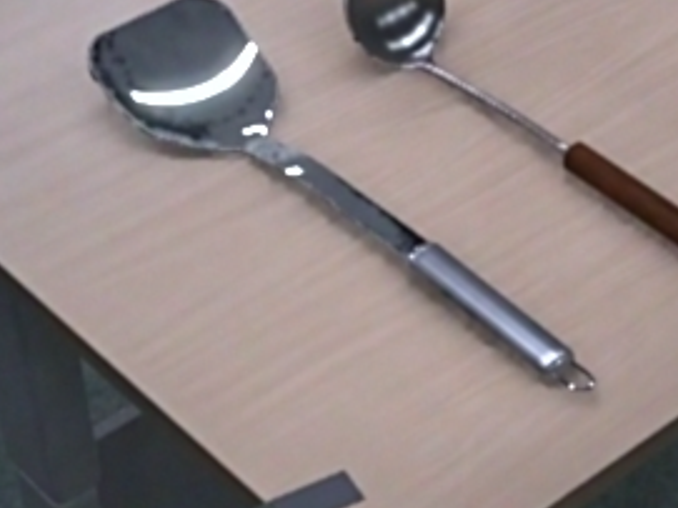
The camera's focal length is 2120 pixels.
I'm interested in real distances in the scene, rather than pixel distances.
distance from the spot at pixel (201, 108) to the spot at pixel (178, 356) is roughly 0.2 meters
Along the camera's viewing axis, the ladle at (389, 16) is 1.2 meters out.
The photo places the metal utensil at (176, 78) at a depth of 1.2 meters.
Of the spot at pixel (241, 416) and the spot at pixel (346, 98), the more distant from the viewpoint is the spot at pixel (346, 98).
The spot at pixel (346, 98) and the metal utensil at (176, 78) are 0.1 meters apart.
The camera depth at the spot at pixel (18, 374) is 1.3 meters.
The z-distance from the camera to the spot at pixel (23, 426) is 1.3 meters.
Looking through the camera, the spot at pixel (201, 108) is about 1.2 meters away.
